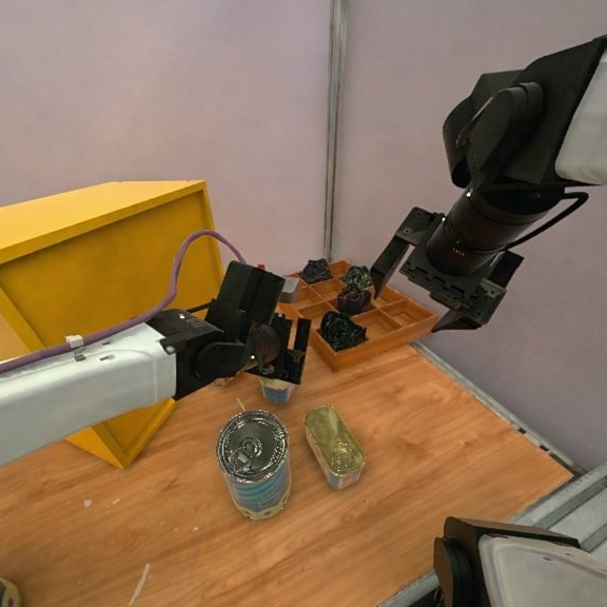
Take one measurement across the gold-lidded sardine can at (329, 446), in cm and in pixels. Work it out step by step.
Actual span ≈ 6.2 cm
Endpoints: (315, 454), (352, 436)
Apparent span = √((352 − 315)² + (454 − 436)²) = 41 px
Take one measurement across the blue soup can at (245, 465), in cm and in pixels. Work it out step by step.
Actual span ≈ 8.1 cm
Endpoints: (220, 467), (289, 463)
Apparent span = √((289 − 220)² + (467 − 463)²) = 69 px
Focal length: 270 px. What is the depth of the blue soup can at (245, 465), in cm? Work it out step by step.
Distance from the camera = focal length × actual span / apparent span = 270 × 8.1 / 69 = 31.7 cm
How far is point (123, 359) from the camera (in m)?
0.190
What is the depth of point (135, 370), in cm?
19.6
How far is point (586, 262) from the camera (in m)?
0.343
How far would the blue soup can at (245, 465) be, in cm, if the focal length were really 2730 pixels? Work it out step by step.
Distance from the camera = focal length × actual span / apparent span = 2730 × 8.1 / 69 = 320.5 cm
